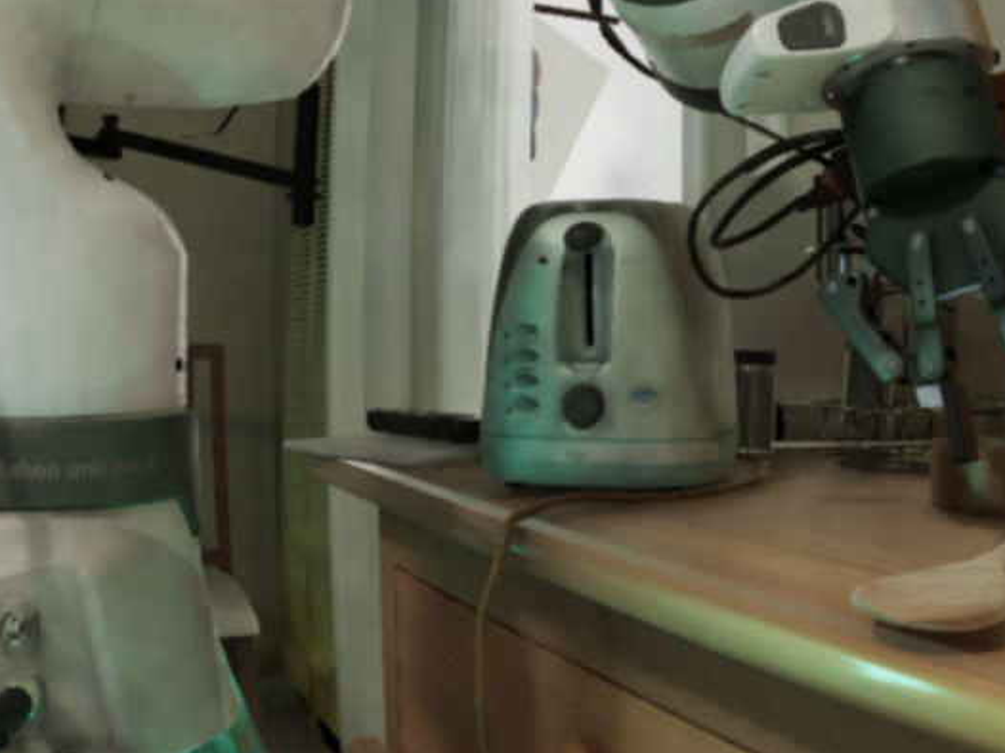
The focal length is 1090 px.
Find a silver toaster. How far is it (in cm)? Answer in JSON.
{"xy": [620, 320], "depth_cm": 64.5}
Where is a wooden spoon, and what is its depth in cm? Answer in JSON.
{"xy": [984, 593], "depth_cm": 35.7}
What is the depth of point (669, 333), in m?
0.650
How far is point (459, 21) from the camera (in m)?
1.877
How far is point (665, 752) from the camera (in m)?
0.546
